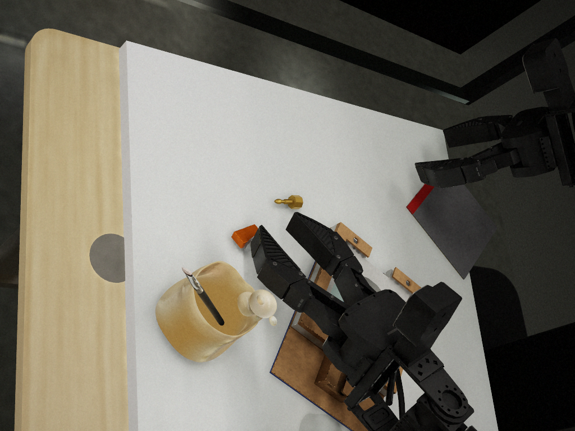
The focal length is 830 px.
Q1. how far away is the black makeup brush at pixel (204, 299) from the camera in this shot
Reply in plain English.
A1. Relative to the camera, the black makeup brush at pixel (204, 299) sits at a depth of 0.772m.

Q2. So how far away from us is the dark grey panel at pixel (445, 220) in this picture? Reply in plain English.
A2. Relative to the camera, the dark grey panel at pixel (445, 220) sits at a depth of 1.119m.

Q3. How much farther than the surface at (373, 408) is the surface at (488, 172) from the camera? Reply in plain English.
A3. Subtracting the depth of the surface at (373, 408) from that of the surface at (488, 172) gives 0.178m.

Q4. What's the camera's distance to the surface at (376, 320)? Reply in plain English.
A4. The surface at (376, 320) is at a depth of 0.794m.

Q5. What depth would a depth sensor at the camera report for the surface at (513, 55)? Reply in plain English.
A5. The camera is separated from the surface at (513, 55) by 2.237m.

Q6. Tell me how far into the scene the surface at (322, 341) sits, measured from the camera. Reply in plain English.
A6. The distance between the camera and the surface at (322, 341) comes out to 0.895m.

